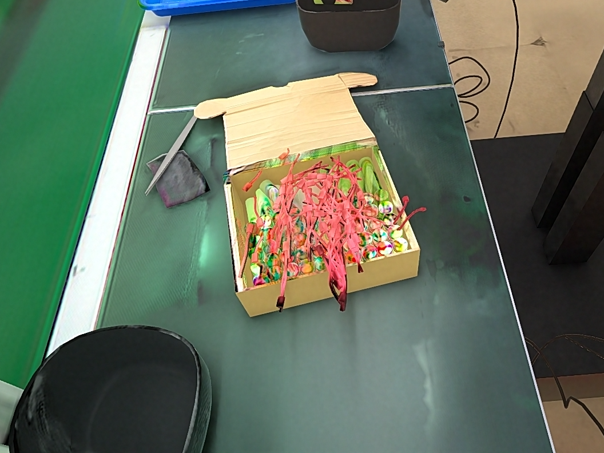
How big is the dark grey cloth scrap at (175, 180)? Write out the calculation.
Physical span ≈ 5.1 cm
Edges: (157, 190), (198, 168)
Span in the image = sqrt((198 - 157)^2 + (190 - 168)^2) = 47 px
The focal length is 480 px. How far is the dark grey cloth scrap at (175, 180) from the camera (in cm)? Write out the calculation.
Depth = focal length * physical span / span in the image = 480 * 5.1 / 47 = 52.1 cm
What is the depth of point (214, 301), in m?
0.465
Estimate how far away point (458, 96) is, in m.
1.662
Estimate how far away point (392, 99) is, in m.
0.609
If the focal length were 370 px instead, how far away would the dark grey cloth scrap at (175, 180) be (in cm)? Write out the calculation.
Depth = focal length * physical span / span in the image = 370 * 5.1 / 47 = 40.1 cm
